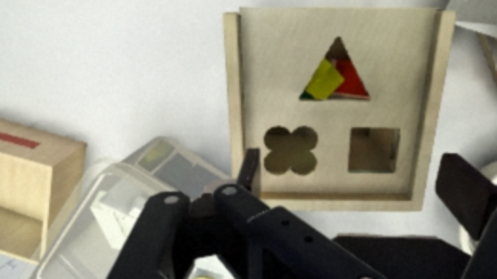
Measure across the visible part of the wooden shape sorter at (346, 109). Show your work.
Actual size ≈ 13.8 cm
Edge pixels: (228, 109), (439, 109)
Size in pixels = 439 - 228 = 211 px
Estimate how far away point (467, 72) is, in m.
0.343
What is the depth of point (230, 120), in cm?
21.7
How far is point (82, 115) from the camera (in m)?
0.373
